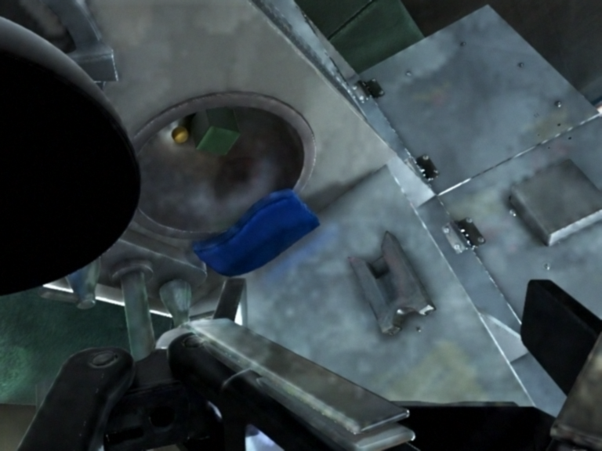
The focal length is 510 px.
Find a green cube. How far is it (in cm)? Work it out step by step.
Location: (208, 128)
Endpoints: (193, 137), (238, 126)
Size in the image = √((238 − 193)² + (137 − 126)²) = 46 px
Real size ≈ 4.0 cm
Distance = focal length × real size ÷ size in the image = 510 × 4.0 ÷ 46 = 44.3 cm
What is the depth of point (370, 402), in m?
0.074
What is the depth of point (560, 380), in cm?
13.7
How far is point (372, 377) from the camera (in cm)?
41.7
